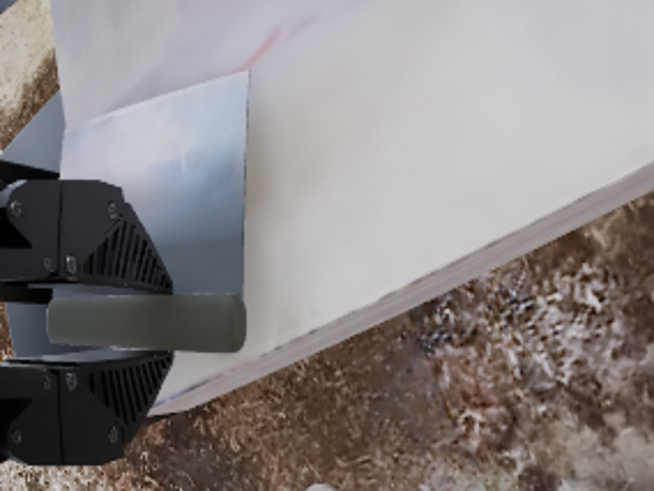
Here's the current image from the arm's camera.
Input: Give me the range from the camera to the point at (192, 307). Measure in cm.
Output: about 19.6 cm
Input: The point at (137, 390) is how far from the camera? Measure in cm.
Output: about 17.3 cm
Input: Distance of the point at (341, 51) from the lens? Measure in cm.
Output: about 19.2 cm
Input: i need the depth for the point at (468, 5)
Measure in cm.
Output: about 17.1 cm
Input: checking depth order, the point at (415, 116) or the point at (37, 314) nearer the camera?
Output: the point at (415, 116)
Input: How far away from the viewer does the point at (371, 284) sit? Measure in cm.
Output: about 17.8 cm
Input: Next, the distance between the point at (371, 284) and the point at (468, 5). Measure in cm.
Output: about 9.1 cm
